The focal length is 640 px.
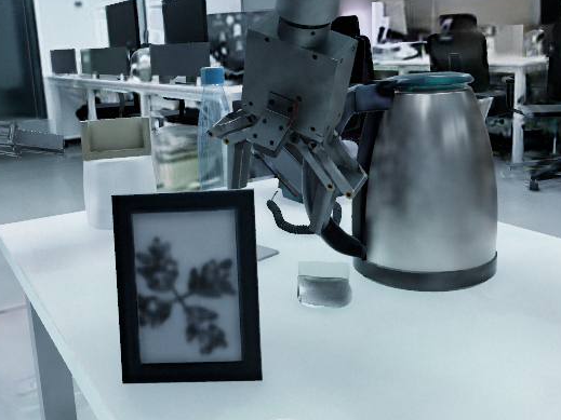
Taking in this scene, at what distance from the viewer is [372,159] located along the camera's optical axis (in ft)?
2.24

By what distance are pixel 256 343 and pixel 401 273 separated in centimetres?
22.7

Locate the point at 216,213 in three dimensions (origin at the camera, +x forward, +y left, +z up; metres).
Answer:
(0.501, 0.050, -0.002)

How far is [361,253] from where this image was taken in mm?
705

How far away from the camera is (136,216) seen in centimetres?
50.1

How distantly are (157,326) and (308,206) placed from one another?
0.24 metres

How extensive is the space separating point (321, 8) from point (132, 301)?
10.60 inches

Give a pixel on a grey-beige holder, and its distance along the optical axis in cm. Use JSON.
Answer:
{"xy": [109, 146], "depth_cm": 94.6}

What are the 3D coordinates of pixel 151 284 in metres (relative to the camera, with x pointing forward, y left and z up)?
(0.507, 0.103, -0.059)

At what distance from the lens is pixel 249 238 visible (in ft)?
1.64

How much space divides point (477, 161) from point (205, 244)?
0.31m

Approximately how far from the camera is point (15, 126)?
88.9 cm

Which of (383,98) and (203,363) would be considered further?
(383,98)

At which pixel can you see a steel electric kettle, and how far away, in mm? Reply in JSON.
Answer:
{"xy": [444, 197], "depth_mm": 654}

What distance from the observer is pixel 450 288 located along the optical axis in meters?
0.68

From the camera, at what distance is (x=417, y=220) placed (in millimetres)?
662

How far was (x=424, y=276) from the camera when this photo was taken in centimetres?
67.4
